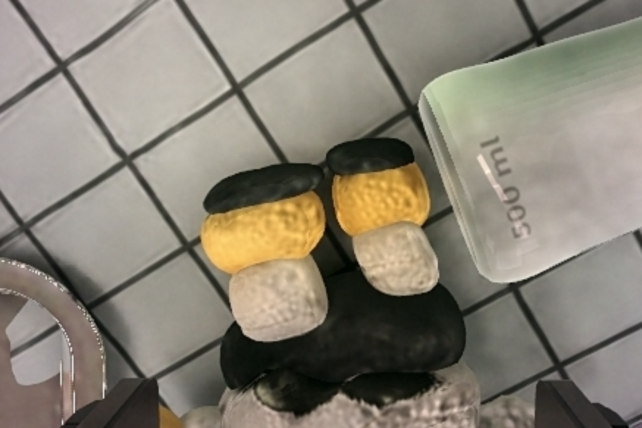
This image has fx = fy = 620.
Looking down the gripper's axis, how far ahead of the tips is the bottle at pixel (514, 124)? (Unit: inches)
0.5 inches in the pointing direction.
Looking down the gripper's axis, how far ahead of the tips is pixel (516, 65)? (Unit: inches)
1.1 inches in the pointing direction.
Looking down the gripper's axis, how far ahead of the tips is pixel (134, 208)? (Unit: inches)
2.9 inches in the pointing direction.
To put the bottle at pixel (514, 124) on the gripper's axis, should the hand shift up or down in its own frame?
The gripper should go up.
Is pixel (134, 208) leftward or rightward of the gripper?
Left, I think.
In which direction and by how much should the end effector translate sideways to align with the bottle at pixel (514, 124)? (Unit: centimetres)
Estimate: 4.1 centimetres right.
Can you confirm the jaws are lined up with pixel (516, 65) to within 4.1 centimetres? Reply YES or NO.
NO
